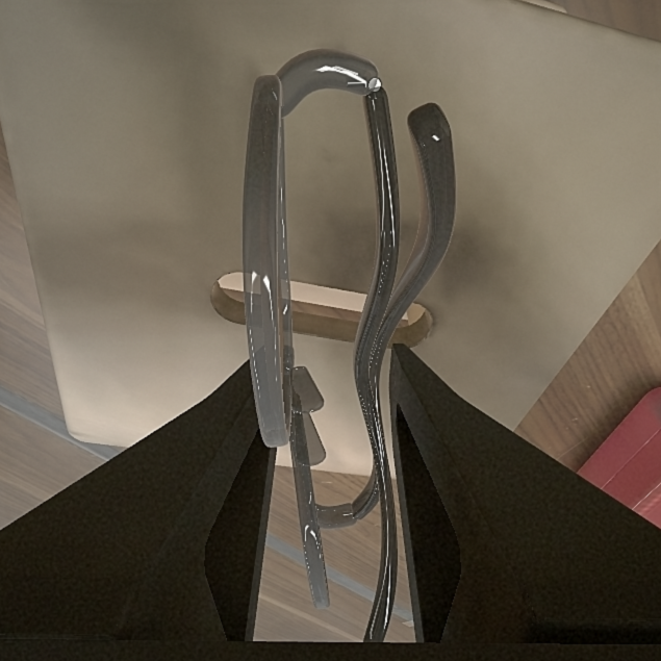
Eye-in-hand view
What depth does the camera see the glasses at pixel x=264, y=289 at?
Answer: 55 millimetres
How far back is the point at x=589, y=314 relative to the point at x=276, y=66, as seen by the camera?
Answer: 40 millimetres
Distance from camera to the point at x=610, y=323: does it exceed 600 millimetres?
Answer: No
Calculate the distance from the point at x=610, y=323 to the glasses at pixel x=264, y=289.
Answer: 281 millimetres
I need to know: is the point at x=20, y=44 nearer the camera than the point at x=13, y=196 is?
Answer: Yes
